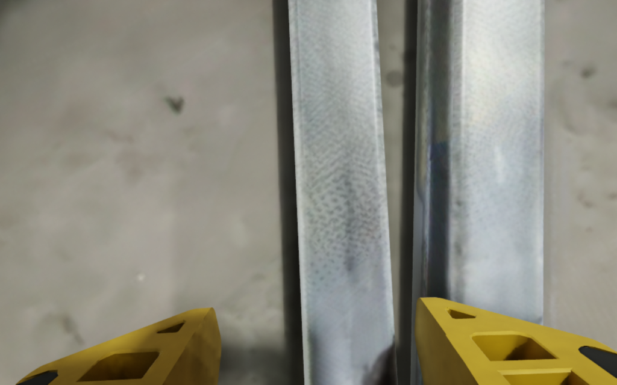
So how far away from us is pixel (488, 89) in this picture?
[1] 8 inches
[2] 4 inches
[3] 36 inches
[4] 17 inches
[2]
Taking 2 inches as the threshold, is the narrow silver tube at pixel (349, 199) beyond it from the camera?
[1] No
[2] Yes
[2]
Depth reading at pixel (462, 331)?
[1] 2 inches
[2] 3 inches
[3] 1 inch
[2]
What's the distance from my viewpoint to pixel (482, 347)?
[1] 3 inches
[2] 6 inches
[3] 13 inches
[1]
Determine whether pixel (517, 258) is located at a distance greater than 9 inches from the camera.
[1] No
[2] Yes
[1]
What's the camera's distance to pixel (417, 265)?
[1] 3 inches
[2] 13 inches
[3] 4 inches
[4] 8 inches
[3]
